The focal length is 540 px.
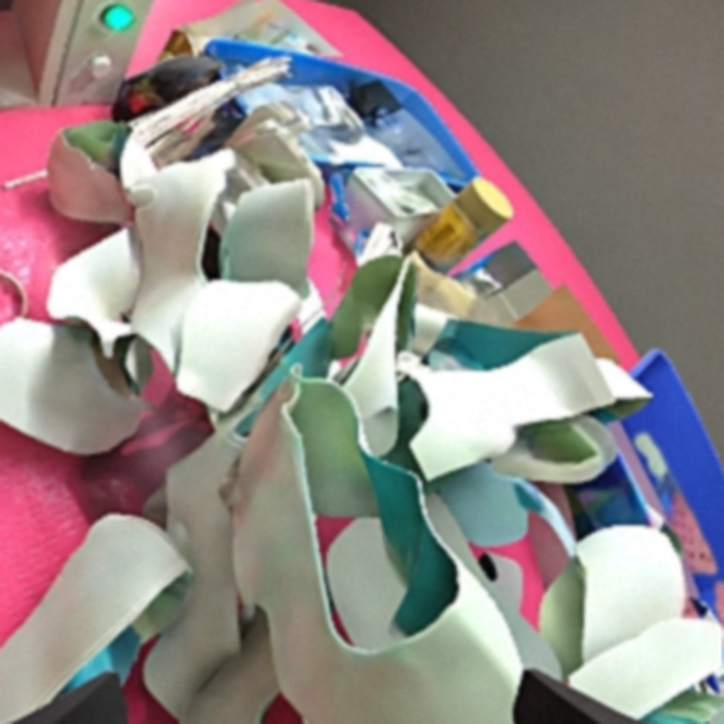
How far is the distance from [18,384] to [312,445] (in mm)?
213

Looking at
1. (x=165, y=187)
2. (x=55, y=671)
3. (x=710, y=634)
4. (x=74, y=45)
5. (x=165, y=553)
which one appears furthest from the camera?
(x=74, y=45)

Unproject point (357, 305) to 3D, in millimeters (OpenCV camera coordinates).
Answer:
(-3, -41, 398)

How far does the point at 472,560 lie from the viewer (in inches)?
13.83

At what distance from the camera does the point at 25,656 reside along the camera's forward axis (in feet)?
0.792

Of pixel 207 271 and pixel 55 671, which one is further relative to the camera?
pixel 207 271

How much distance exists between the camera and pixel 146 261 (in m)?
0.415

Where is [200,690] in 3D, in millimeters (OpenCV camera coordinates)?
(-105, 208, 292)

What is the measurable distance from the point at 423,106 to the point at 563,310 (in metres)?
0.570

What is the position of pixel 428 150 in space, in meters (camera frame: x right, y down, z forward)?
(0.121, -0.385, 0.936)

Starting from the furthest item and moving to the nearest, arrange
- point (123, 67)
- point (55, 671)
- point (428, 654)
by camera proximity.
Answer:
point (123, 67) > point (55, 671) > point (428, 654)

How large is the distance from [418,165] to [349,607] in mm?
818

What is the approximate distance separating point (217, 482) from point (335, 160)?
19.41 inches

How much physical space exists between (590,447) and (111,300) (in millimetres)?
417

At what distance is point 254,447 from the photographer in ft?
0.980

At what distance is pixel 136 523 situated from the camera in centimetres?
31.2

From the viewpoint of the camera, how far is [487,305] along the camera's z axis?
743mm

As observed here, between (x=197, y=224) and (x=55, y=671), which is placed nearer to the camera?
(x=55, y=671)

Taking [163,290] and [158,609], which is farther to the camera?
[163,290]

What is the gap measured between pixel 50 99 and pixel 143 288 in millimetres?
374

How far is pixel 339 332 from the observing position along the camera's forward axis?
396mm

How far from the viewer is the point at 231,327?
1.136ft

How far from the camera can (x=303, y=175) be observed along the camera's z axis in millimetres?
555
